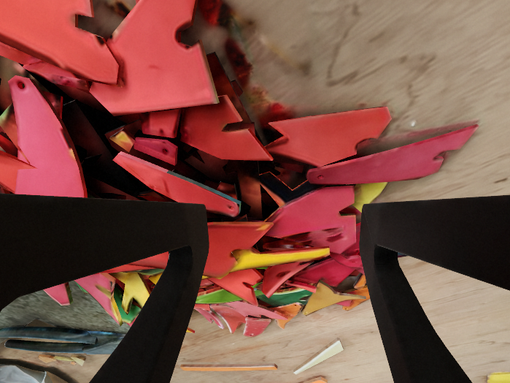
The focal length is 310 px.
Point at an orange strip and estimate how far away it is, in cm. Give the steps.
Location: (224, 368)
Edge pixels: (180, 367), (277, 367)
Size in pixels = 277 - 180 = 97 px
Actual size ≈ 11.0 cm
Distance = focal length * actual size / size in pixels = 310 * 11.0 / 97 = 35.2 cm
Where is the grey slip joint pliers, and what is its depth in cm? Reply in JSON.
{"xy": [106, 346], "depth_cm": 26.2}
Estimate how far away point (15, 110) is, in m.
0.117
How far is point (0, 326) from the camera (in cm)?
26.6
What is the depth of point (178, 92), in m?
0.117
